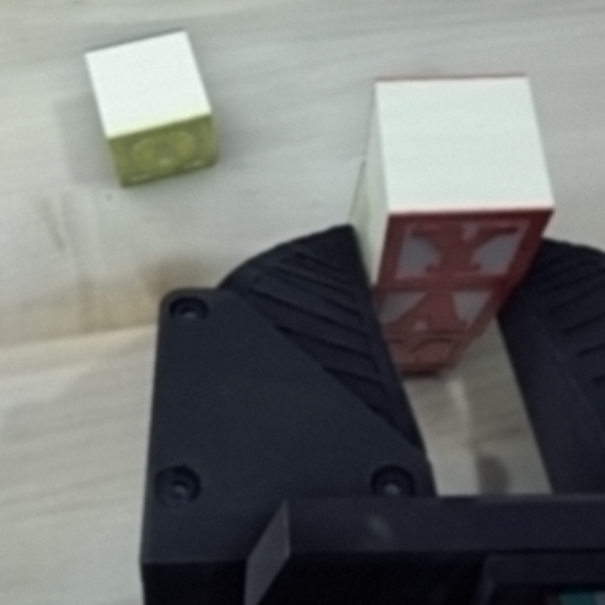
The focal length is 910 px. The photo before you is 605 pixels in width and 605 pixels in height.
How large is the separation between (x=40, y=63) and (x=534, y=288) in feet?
0.584

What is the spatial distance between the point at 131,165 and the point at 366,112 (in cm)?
7.6

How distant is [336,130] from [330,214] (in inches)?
1.16

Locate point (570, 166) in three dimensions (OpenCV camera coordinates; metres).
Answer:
(0.082, -0.042, 0.278)

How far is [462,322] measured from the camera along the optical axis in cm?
20.5

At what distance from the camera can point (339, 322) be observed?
0.554ft

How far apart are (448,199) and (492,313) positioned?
4.9 cm

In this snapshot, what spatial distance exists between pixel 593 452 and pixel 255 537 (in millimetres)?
56

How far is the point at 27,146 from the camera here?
0.896 ft

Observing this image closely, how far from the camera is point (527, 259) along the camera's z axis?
175 millimetres

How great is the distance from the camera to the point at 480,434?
0.247 meters

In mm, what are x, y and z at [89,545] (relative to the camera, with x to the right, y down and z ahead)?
(-53, 60, 233)

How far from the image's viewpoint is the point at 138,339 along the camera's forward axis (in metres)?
0.253

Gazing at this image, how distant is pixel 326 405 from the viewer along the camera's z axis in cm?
14.0

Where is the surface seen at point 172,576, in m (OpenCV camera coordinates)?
(-0.017, 0.035, 0.122)

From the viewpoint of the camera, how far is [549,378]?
16.7cm

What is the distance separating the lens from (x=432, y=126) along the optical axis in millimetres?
165

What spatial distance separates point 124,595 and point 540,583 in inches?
5.80
